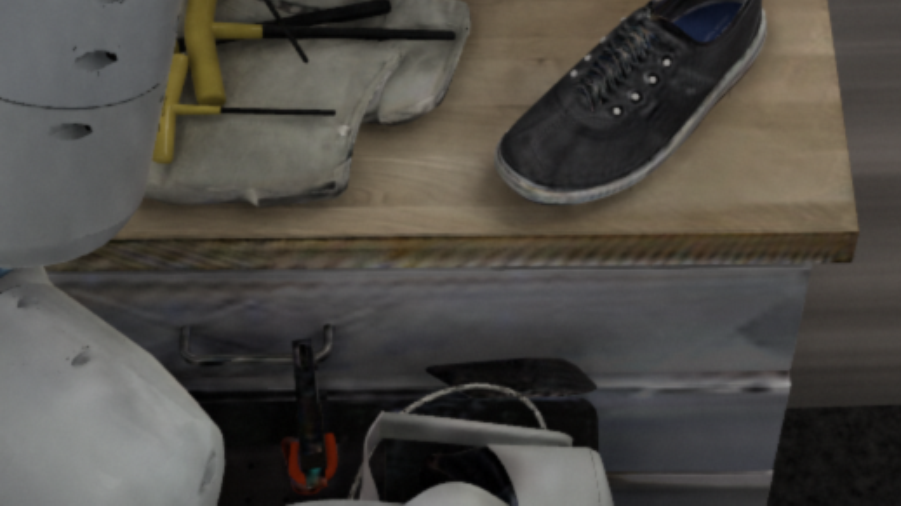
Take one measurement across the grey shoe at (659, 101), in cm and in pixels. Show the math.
Physical size ≈ 9.2 cm
Endpoints: (600, 41), (692, 135)
Size in the image = √((692 − 600)² + (135 − 41)²) = 132 px
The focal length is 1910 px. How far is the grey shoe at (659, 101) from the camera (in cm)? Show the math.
Depth = focal length × physical size ÷ size in the image = 1910 × 9.2 ÷ 132 = 133.1 cm
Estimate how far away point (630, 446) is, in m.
1.497
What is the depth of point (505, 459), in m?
1.207
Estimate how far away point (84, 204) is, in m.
0.801
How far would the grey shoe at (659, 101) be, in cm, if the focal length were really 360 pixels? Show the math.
Depth = focal length × physical size ÷ size in the image = 360 × 9.2 ÷ 132 = 25.1 cm
